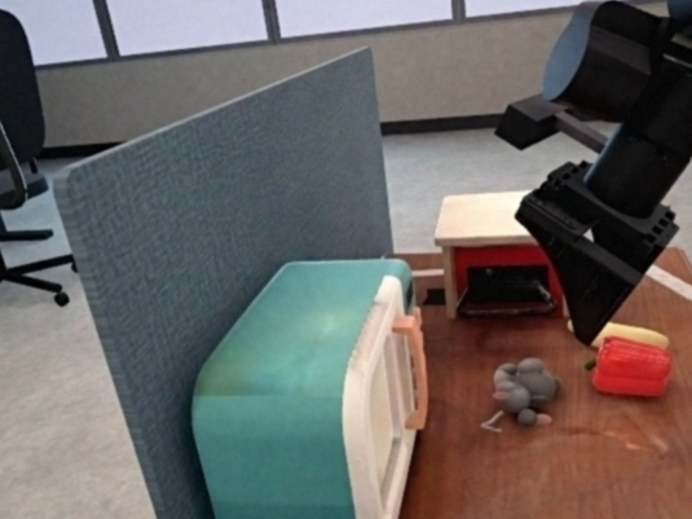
Say whether the surface at (87, 487) is located less than 100 centimetres from the camera that shot this. (yes/no)
no
I'd like the distance from the camera to the surface at (458, 385). Use cm. Round it. Say it as you would aloud.
sixty-one centimetres
Quick sanity check: the red toy bell pepper near (644, 366) more than 40 centimetres out from the camera? (yes/no)
yes
Estimate how far from the lens the grey plush mouse near (508, 395) is. Use cm. Round it. Say it as you would aloud.
fifty-three centimetres
